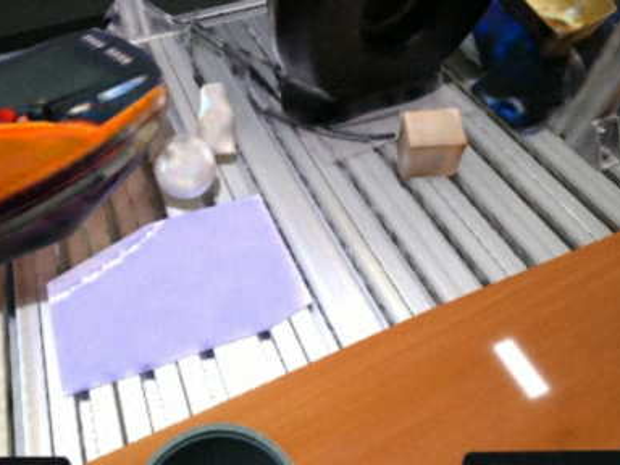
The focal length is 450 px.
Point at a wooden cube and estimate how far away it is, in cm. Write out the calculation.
Location: (427, 154)
Edges: (397, 145), (466, 140)
Apparent span = sqrt((466 - 397)**2 + (145 - 140)**2) = 69 px
Physical span ~ 6.0 cm
Depth = focal length * physical span / apparent span = 450 * 6.0 / 69 = 39.1 cm
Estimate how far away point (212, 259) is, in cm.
37.5
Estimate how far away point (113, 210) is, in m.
0.429
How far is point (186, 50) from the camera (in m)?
0.584
